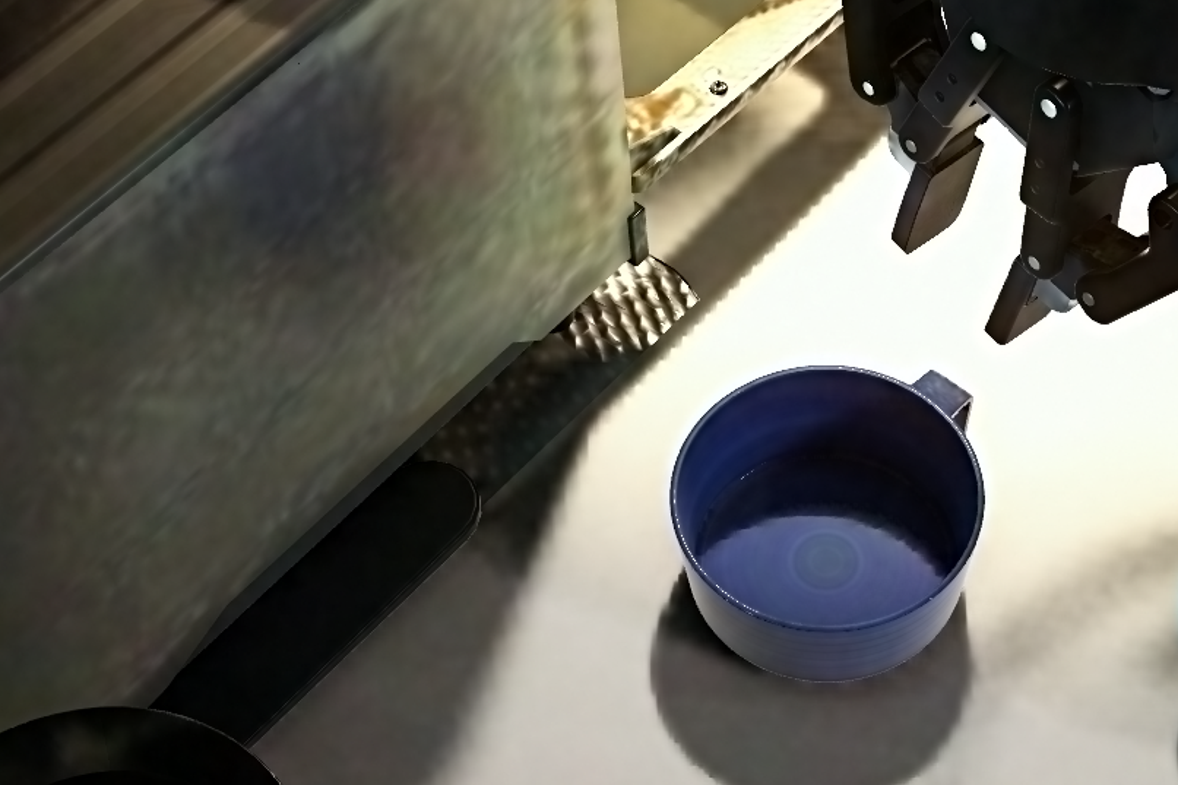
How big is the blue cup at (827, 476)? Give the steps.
Physical span: about 11.3 cm
Edge pixels: (827, 364), (827, 682)
Apparent span = 682 - 364 = 318 px
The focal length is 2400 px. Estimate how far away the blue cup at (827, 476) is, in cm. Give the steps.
Depth = focal length * physical span / apparent span = 2400 * 11.3 / 318 = 85.3 cm
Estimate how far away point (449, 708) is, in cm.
83.3
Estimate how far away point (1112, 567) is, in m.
0.86
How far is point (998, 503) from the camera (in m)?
0.88
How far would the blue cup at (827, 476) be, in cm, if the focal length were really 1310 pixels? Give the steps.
Depth = focal length * physical span / apparent span = 1310 * 11.3 / 318 = 46.6 cm
